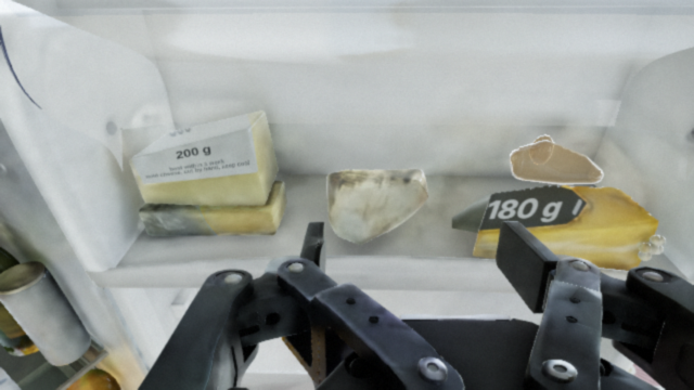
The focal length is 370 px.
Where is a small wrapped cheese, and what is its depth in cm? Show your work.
Pixel: (356, 213)
Endpoints: (327, 207), (421, 205)
Span in pixels = √((421 − 327)² + (207 − 205)²) = 94 px
True span ≈ 5.8 cm
Depth = focal length × true span ÷ span in pixels = 370 × 5.8 ÷ 94 = 22.8 cm
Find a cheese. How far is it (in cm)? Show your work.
Pixel: (233, 224)
Endpoints: (146, 229), (286, 206)
Span in pixels = √((286 − 146)² + (229 − 206)²) = 142 px
True span ≈ 8.8 cm
Depth = focal length × true span ÷ span in pixels = 370 × 8.8 ÷ 142 = 22.9 cm
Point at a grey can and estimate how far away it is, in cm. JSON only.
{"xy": [41, 293], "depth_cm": 47.2}
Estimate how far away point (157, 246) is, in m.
0.233
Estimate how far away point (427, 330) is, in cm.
9.1
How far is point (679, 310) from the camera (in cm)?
9.7
